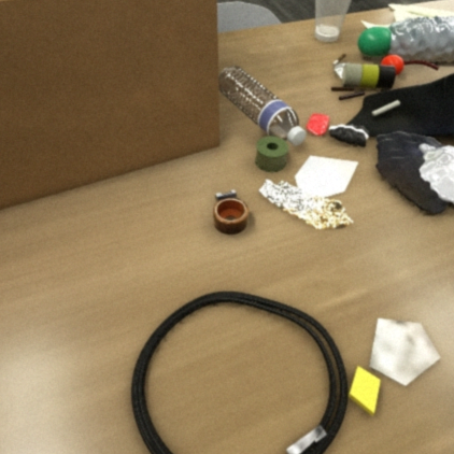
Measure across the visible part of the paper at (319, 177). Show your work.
Physical size ≈ 8.3 cm
Edge pixels: (296, 174), (349, 181)
Apparent size = √((349 - 296)² + (181 - 174)²) = 53 px
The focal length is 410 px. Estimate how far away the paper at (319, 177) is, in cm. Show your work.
Depth = focal length × physical size / apparent size = 410 × 8.3 / 53 = 64.2 cm
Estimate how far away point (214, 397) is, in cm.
40.8
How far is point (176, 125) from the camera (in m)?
0.610
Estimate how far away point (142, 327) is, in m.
0.455
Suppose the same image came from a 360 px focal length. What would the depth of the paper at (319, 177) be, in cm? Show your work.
Depth = focal length × physical size / apparent size = 360 × 8.3 / 53 = 56.4 cm
